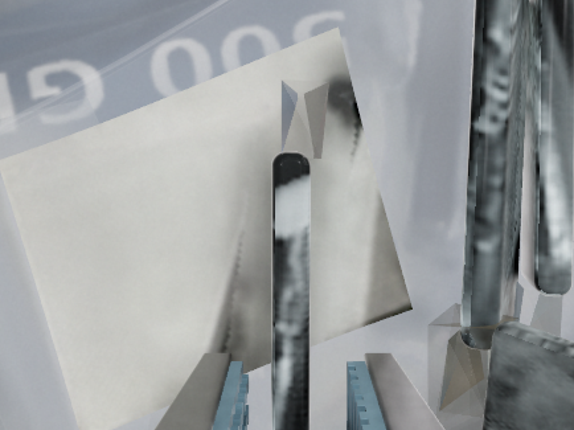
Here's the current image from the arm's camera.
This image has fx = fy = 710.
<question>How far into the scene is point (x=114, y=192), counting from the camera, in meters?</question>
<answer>The depth is 0.144 meters.</answer>
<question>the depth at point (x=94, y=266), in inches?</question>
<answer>Estimated at 5.7 inches.</answer>
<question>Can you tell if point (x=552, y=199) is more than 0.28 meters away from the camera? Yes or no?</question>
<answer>no</answer>
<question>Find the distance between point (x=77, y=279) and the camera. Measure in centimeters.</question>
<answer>Roughly 14.4 centimeters.</answer>
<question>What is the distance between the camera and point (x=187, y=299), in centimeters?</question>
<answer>Depth: 14.6 centimeters.</answer>
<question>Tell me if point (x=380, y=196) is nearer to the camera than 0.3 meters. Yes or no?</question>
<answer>yes</answer>
